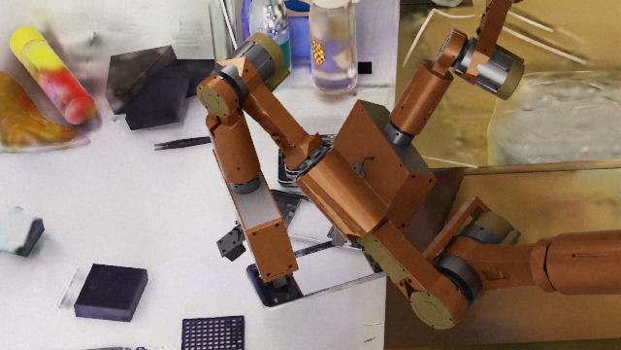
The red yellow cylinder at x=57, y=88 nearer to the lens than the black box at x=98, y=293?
no
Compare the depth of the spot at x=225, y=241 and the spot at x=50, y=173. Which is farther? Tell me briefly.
The spot at x=50, y=173 is farther.
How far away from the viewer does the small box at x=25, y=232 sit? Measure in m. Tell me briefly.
Its depth is about 1.94 m.
